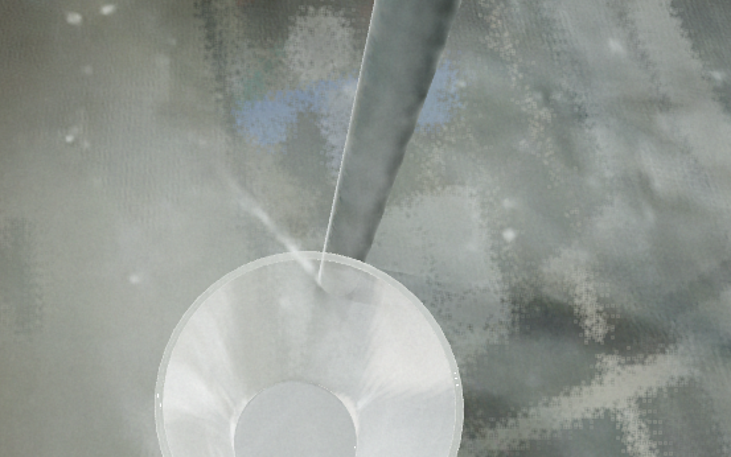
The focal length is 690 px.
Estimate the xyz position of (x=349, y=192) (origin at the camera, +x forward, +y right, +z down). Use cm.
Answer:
(19.0, -0.4, -1.0)

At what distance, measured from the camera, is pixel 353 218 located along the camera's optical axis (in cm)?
20.1

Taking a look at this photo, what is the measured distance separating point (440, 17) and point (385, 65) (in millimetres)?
17

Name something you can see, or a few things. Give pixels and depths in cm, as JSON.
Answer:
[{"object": "translucent plastic cup", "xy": [295, 403], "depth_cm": 24.4}]

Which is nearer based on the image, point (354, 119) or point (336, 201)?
point (354, 119)

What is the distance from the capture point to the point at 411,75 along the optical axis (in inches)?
5.53

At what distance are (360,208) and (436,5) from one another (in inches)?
3.15

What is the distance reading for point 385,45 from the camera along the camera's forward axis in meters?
0.135

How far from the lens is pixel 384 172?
17.6 centimetres

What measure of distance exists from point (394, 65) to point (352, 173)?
47 mm

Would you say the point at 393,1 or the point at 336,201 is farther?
the point at 336,201

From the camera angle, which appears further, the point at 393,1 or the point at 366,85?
the point at 366,85

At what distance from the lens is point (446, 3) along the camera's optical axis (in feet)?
0.404

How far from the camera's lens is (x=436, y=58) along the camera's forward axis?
139mm

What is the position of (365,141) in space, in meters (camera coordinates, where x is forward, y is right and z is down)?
(0.165, 0.000, -0.020)

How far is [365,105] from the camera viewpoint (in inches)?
6.07

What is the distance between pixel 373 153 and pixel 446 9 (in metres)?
0.049

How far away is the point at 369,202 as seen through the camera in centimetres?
19.1
